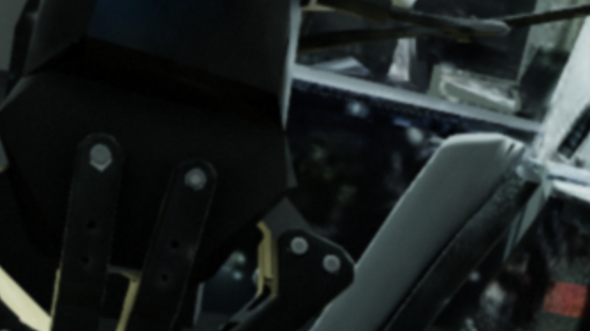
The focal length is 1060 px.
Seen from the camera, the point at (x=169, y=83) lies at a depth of 0.29 m.
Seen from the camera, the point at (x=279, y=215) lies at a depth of 0.30 m.
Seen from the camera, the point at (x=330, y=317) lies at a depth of 1.36 m.
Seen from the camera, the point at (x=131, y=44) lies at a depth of 0.27 m.
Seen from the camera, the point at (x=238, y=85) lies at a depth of 0.29 m.
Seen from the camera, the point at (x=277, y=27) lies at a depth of 0.29 m.
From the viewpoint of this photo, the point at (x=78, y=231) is 0.28 m away.
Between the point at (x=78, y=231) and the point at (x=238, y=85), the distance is 0.06 m.
